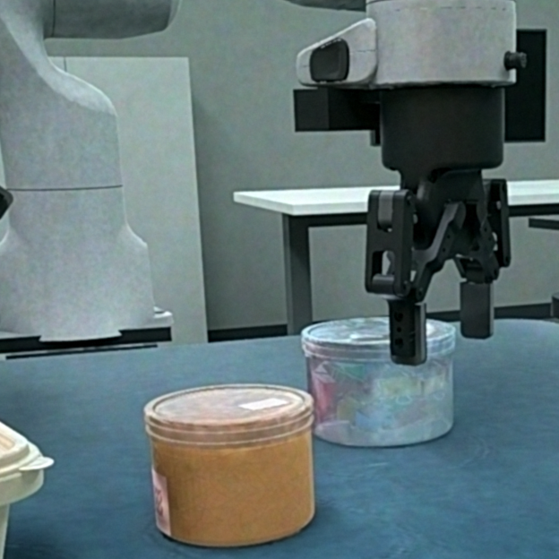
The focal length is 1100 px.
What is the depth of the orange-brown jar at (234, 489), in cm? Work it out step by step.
Real size: about 7.9 cm
Edges: (154, 495), (313, 485)
Size in pixels = sqrt((313 - 154)^2 + (495 - 485)^2) = 159 px
Depth = focal length * real size / size in pixels = 1100 * 7.9 / 159 = 54.7 cm
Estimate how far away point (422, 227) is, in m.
0.651
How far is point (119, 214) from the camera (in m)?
1.073
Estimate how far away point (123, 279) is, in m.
1.076
